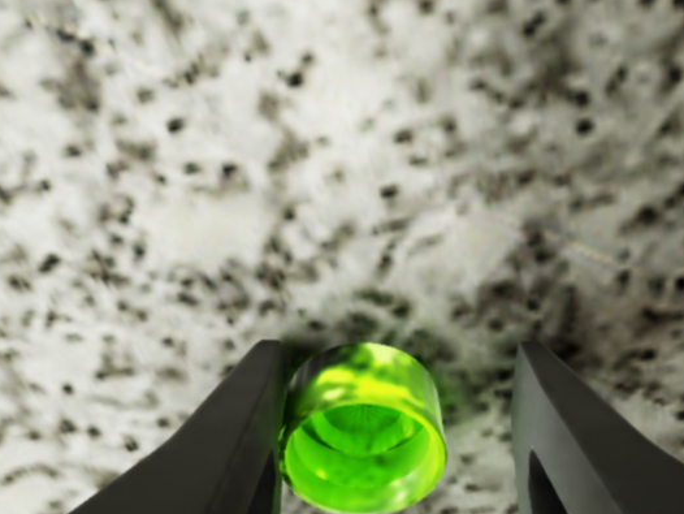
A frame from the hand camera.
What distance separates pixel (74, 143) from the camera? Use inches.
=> Roughly 4.5 inches.
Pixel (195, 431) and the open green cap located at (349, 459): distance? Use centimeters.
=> I'd say 4.5 centimeters.
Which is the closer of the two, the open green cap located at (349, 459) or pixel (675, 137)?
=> It's pixel (675, 137).
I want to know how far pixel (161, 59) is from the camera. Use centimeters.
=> The camera is 10.7 centimeters from pixel (161, 59).
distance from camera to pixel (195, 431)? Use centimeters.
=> I'd say 9.7 centimeters.
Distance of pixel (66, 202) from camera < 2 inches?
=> no
